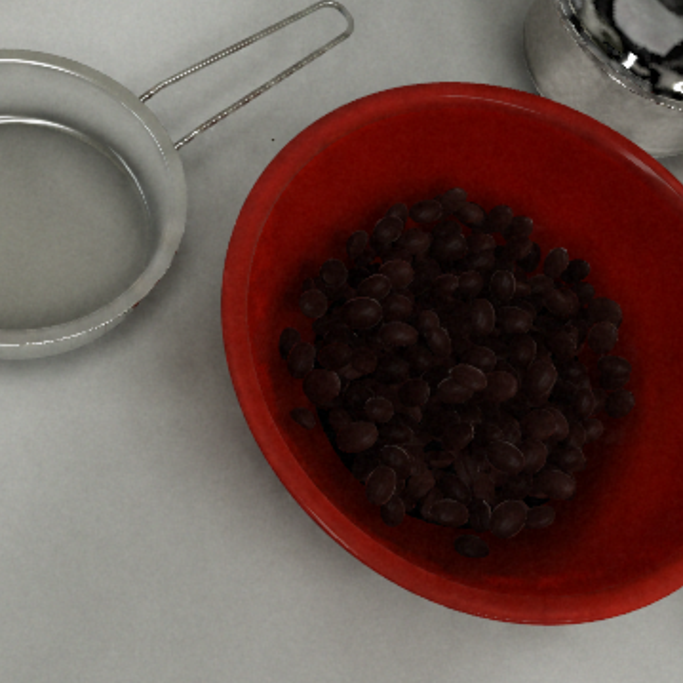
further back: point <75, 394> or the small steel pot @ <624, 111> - The small steel pot @ <624, 111>
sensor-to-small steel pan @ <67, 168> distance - 334 millimetres
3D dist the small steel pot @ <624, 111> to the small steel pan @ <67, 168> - 197 millimetres
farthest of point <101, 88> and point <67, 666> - Point <101, 88>
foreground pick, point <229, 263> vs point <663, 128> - Point <229, 263>
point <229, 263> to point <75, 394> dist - 71 millimetres
